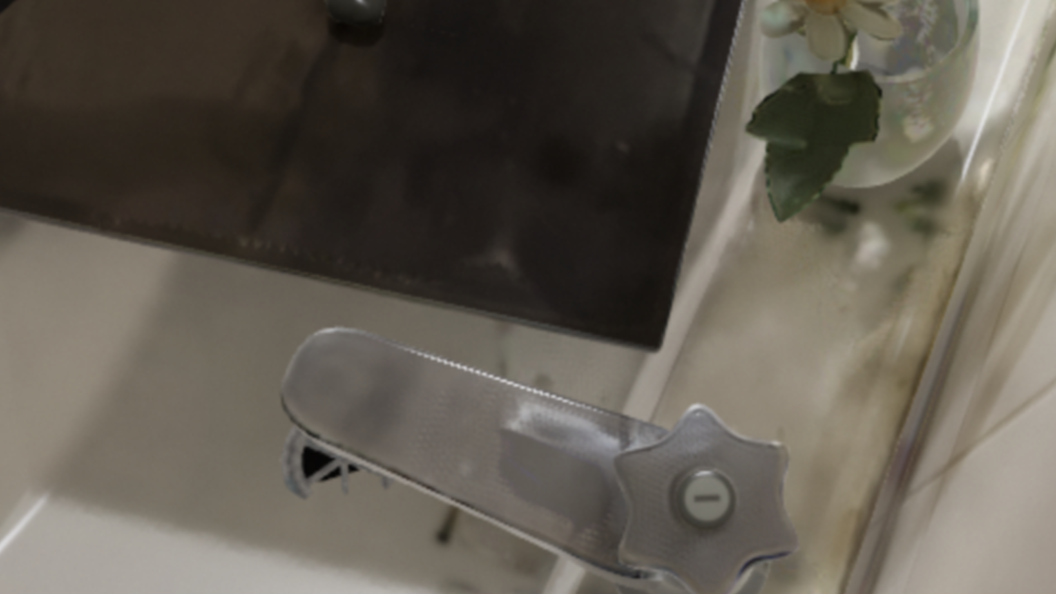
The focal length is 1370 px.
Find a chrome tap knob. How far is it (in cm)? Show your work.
Pixel: (695, 512)
Opposite edges: (627, 511), (783, 500)
Apparent size = sqrt((783 - 627)^2 + (511 - 500)^2) = 156 px
Actual size: about 3.9 cm
Distance = focal length * actual size / apparent size = 1370 * 3.9 / 156 = 34.2 cm
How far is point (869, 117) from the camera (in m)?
0.354
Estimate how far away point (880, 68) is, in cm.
48.4
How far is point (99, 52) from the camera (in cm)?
46.0
